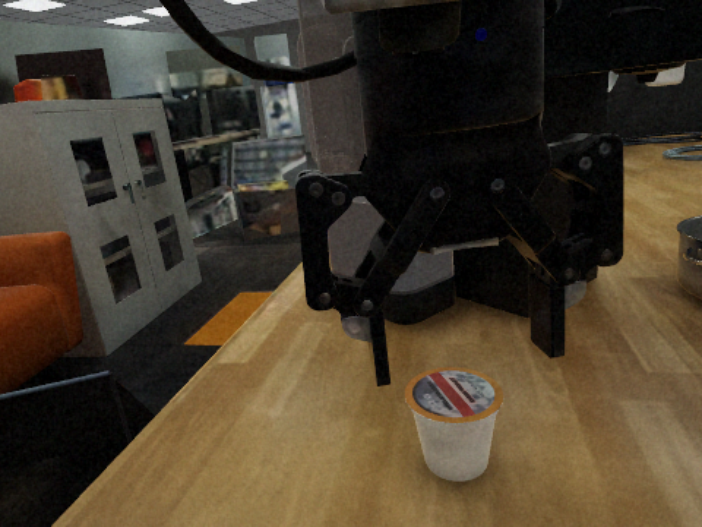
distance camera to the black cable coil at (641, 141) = 1273 mm
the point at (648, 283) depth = 463 mm
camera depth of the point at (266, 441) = 299 mm
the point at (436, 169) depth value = 201 mm
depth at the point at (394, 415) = 311 mm
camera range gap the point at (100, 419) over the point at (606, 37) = 971 mm
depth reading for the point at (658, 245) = 559 mm
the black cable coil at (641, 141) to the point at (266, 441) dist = 1347 mm
